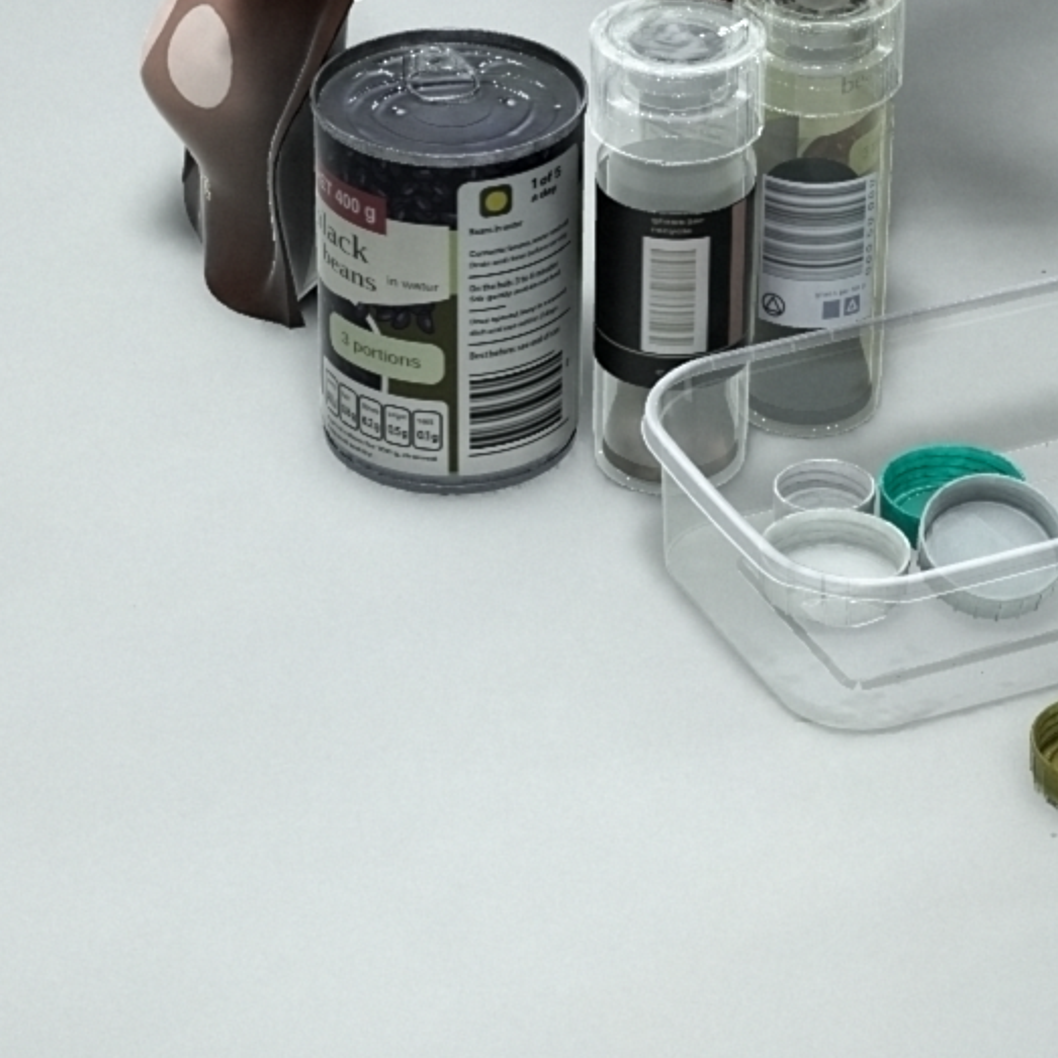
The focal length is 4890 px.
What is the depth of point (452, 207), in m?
1.299
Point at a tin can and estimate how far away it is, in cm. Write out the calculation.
Position in the image: (486, 391)
Endpoints: (449, 28), (449, 495)
Apparent size = 495 - 28 = 467 px
Physical size ≈ 12.9 cm
Depth = focal length × physical size / apparent size = 4890 × 12.9 / 467 = 135.1 cm
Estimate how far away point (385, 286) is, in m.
1.316
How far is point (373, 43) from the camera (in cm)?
134.8
